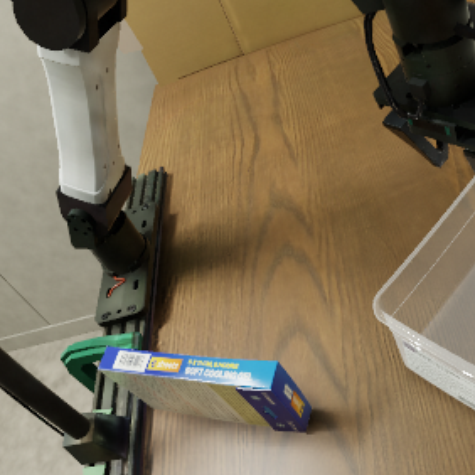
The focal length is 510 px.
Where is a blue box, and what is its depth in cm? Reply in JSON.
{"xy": [221, 396], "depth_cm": 40.9}
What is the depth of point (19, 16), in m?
0.351
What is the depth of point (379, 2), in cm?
30.2
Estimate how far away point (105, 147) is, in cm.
48.6
